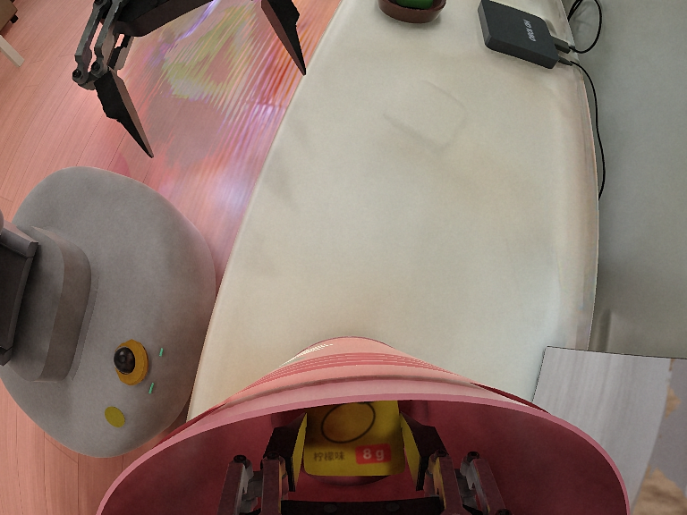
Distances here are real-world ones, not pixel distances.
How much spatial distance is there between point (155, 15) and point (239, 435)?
0.801ft

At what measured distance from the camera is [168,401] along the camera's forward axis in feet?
1.550

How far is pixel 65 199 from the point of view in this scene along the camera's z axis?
45.5cm

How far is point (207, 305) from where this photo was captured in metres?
0.575

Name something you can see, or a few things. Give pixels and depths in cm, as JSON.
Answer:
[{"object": "small black box", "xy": [532, 41], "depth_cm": 30.3}]

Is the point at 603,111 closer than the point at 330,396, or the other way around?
the point at 330,396

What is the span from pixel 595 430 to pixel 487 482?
0.177 meters

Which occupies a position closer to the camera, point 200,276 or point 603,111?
point 603,111

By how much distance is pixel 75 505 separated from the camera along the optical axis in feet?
1.794

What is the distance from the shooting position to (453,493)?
8.0 centimetres

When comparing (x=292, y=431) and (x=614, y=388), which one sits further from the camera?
(x=614, y=388)

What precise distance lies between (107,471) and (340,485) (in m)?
0.838

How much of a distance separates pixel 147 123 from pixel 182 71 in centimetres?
21.4

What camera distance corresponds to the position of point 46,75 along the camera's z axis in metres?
0.887

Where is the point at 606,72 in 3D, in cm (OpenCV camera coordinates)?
(39.2, -27.5, 31.7)

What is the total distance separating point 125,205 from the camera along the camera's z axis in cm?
45.8

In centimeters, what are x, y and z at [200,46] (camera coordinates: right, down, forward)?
(-48.0, -71.1, 86.4)

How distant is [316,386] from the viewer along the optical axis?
0.054m
